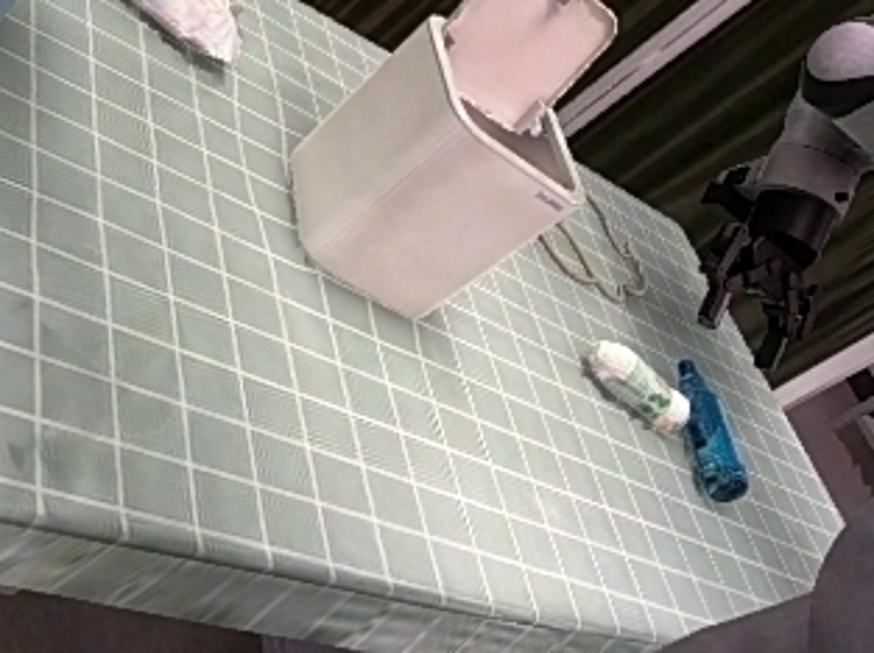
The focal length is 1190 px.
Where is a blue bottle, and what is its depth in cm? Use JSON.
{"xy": [705, 408], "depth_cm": 113.9}
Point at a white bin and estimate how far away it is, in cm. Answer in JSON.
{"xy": [476, 160], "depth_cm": 81.1}
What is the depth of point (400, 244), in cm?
86.5
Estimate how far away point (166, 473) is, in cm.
64.3
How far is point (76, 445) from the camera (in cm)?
61.2
